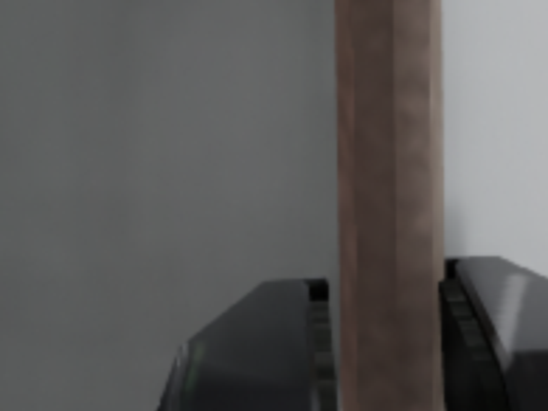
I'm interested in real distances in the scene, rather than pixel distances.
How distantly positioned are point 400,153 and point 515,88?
0.068 m

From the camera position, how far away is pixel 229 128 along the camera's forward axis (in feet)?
0.553

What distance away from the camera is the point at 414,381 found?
103mm

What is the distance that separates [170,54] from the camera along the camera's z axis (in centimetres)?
16.6

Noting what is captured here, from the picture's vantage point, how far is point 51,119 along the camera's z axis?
0.168 metres

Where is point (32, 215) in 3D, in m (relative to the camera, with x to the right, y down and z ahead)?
(-0.027, 0.001, 0.172)

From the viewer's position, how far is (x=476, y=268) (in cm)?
10.3

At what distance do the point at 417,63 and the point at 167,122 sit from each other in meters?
0.070

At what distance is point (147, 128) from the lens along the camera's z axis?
0.169 m

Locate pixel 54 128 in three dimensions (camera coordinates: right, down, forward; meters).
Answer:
(-0.024, -0.008, 0.169)

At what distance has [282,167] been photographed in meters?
0.170

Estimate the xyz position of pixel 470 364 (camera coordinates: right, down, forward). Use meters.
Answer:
(0.011, 0.009, 0.084)

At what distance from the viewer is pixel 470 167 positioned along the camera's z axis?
0.170 metres

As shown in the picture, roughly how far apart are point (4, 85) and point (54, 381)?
0.115 feet

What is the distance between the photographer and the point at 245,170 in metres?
0.170
